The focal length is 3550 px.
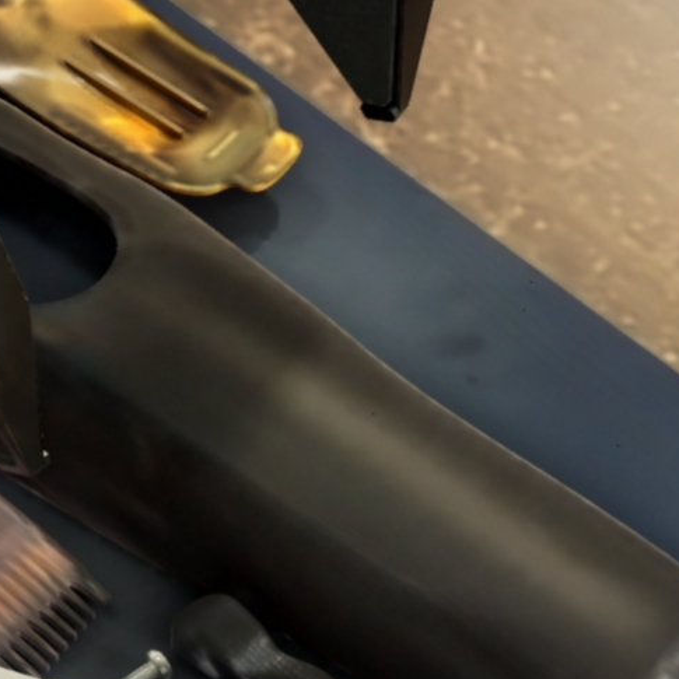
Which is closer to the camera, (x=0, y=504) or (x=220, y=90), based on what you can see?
(x=0, y=504)

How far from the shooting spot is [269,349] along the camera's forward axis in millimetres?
472

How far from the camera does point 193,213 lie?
1.668ft

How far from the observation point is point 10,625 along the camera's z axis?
0.469m

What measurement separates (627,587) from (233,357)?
0.197 ft

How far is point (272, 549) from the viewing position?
0.465 meters

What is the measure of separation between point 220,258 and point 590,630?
0.074 m

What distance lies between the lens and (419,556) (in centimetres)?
45.9

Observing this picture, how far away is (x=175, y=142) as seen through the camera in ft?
1.678

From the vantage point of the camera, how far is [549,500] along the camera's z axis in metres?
0.468

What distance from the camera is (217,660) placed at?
18.24 inches

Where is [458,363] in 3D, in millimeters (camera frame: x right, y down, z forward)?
(17, 3, 497)

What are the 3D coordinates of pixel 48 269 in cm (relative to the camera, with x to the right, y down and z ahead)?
(-4.1, -1.0, 50.2)

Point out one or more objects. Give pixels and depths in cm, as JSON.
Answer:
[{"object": "black lever", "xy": [203, 630], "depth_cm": 46.4}]

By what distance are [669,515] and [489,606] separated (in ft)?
0.132

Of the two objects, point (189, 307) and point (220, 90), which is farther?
point (220, 90)

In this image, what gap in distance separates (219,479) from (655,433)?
0.066m
